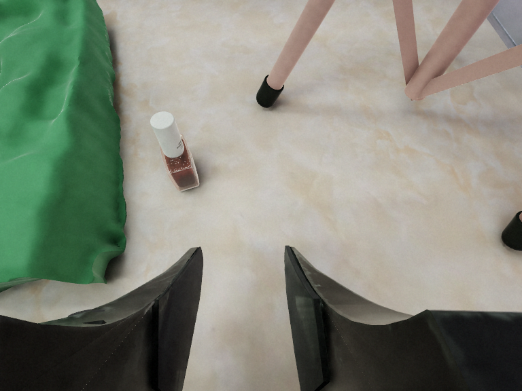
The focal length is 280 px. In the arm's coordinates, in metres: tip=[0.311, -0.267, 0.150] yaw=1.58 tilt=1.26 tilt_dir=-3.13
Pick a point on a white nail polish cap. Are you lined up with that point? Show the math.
White nail polish cap: pixel (169, 134)
Spot straight below the gripper: (247, 270)
Error right in the image ~ -0.049 m
Error up in the image ~ 0.078 m
Image right, in the arm's axes = (cos(yaw), sin(yaw)) = (cos(1.58), sin(1.58)) = (-0.009, 1.000)
Image up, in the arm's axes = (-sin(yaw), cos(yaw)) = (-1.000, -0.009)
Move = error right * image right + error up * image up = -0.049 * (-0.009, 1.000) + 0.078 * (-1.000, -0.009) = (-0.078, -0.050) m
Goal = tip + move = (0.311, -0.267) + (-0.078, -0.050) = (0.233, -0.317) m
Distance to move = sqrt((-0.078)**2 + (-0.050)**2) = 0.093 m
Lined up (within 0.02 m)? 0.093 >= 0.02, so no
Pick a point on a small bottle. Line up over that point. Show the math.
Small bottle: pixel (181, 176)
Spot straight below the gripper: (247, 270)
Error right in the image ~ -0.048 m
Error up in the image ~ 0.065 m
Image right, in the arm's axes = (cos(yaw), sin(yaw)) = (cos(1.58), sin(1.58)) = (-0.009, 1.000)
Image up, in the arm's axes = (-sin(yaw), cos(yaw)) = (-1.000, -0.009)
Move = error right * image right + error up * image up = -0.048 * (-0.009, 1.000) + 0.065 * (-1.000, -0.009) = (-0.065, -0.049) m
Goal = tip + move = (0.311, -0.267) + (-0.065, -0.049) = (0.246, -0.316) m
Distance to move = sqrt((-0.065)**2 + (-0.049)**2) = 0.081 m
Already lined up (within 0.02 m)? 0.081 >= 0.02, so no
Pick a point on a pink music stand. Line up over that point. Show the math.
Pink music stand: pixel (422, 84)
Spot straight below the gripper: (247, 270)
Error right in the image ~ 0.143 m
Error up in the image ~ 0.137 m
Image right, in the arm's axes = (cos(yaw), sin(yaw)) = (cos(1.58), sin(1.58)) = (-0.009, 1.000)
Image up, in the arm's axes = (-sin(yaw), cos(yaw)) = (-1.000, -0.009)
Move = error right * image right + error up * image up = 0.143 * (-0.009, 1.000) + 0.137 * (-1.000, -0.009) = (-0.138, 0.142) m
Goal = tip + move = (0.311, -0.267) + (-0.138, 0.142) = (0.173, -0.125) m
Distance to move = sqrt((-0.138)**2 + 0.142**2) = 0.198 m
Already lined up (within 0.02 m)? 0.198 >= 0.02, so no
